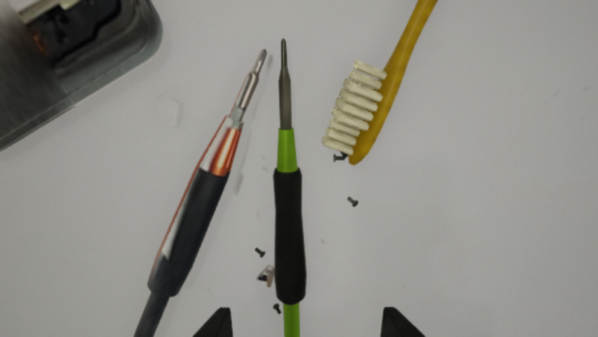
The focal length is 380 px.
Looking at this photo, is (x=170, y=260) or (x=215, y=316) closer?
(x=215, y=316)

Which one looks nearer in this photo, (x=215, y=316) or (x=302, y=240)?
(x=215, y=316)

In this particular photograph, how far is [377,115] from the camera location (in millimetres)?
106

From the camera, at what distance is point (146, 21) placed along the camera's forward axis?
0.104 m

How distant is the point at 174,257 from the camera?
0.398 ft

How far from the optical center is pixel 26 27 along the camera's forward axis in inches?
4.24

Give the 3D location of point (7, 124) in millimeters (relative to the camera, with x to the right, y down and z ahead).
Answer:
(-89, -14, 117)

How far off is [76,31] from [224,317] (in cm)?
8.9

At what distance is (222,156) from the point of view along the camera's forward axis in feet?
0.371

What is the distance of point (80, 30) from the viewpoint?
4.24 inches

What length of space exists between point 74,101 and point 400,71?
9.4 cm

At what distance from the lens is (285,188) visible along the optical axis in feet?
0.385

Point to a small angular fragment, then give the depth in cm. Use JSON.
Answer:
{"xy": [268, 271], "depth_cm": 13.4}

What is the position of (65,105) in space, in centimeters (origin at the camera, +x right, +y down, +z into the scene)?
(-6.8, -1.8, 11.2)

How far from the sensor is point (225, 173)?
11.6cm

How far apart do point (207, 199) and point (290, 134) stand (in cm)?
3.2

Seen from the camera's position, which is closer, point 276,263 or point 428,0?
point 428,0
